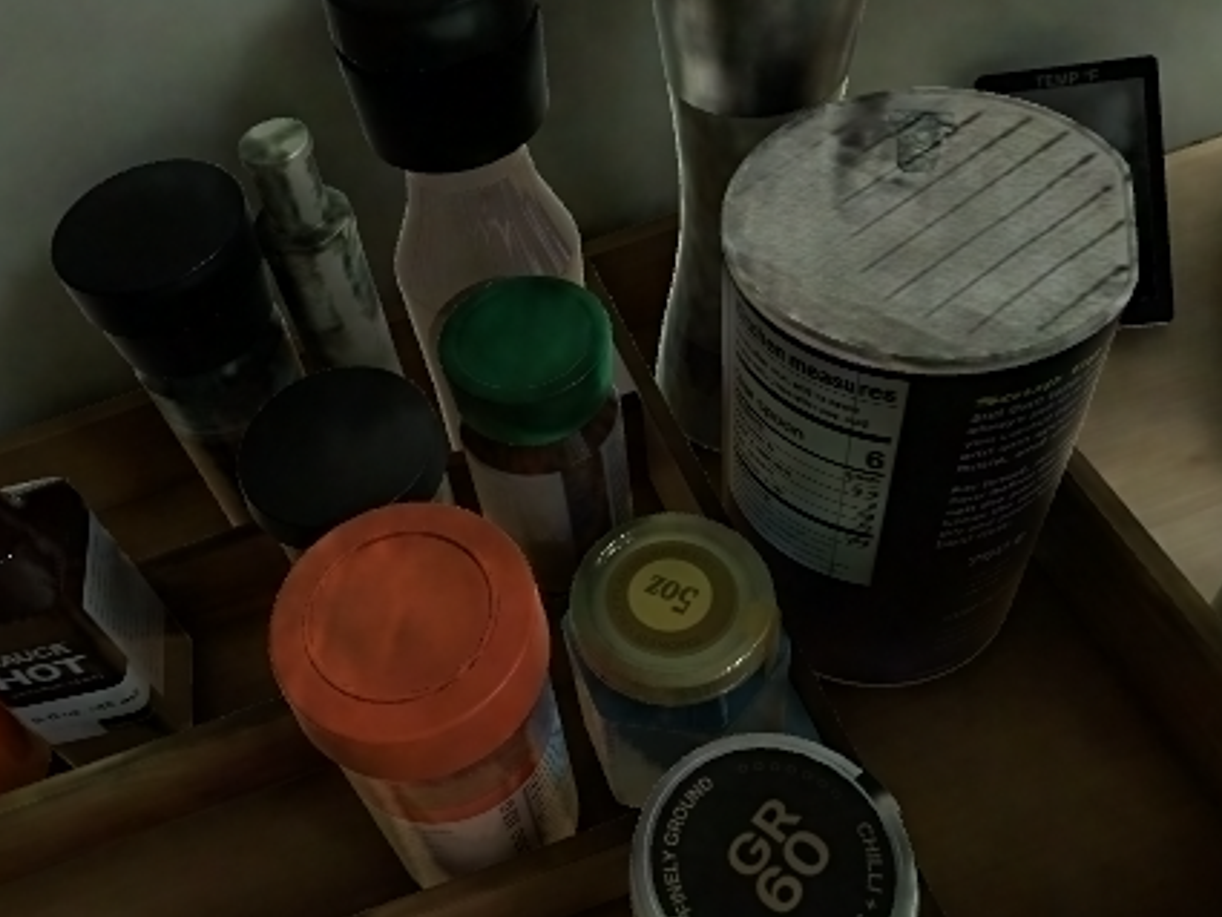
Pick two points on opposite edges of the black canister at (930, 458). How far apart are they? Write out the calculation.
Real span ≈ 15.4 cm
Endpoints: (930, 86), (930, 678)
Span in the image = 678 − 86 = 592 px
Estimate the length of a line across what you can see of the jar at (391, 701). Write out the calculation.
Real span ≈ 5.1 cm
Endpoints: (305, 733), (548, 645)
Span in the image = √((548 − 305)² + (733 − 645)²) = 258 px
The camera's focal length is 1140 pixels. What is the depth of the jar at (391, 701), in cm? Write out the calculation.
Distance from the camera = focal length × real span / span in the image = 1140 × 5.1 / 258 = 22.5 cm
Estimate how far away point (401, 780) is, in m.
0.223
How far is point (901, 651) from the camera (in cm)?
30.4
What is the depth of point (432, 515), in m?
0.240
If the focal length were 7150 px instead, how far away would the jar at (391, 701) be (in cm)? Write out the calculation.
Distance from the camera = focal length × real span / span in the image = 7150 × 5.1 / 258 = 141.3 cm
